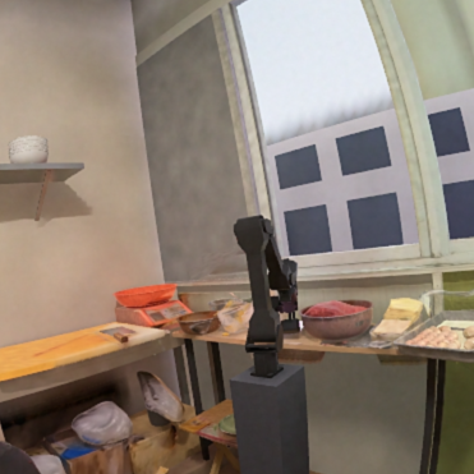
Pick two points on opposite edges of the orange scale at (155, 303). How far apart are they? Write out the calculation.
True size ≈ 31.7 cm
Edge pixels: (115, 312), (182, 302)
Apparent size = sqrt((182 - 115)^2 + (312 - 302)^2) = 68 px
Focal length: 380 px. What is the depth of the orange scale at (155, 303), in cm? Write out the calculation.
Depth = focal length * true size / apparent size = 380 * 31.7 / 68 = 177.1 cm
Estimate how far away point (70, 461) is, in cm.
125.2
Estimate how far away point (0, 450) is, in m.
0.519
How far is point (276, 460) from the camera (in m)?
0.833
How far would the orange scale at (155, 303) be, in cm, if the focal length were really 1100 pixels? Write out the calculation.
Depth = focal length * true size / apparent size = 1100 * 31.7 / 68 = 512.8 cm
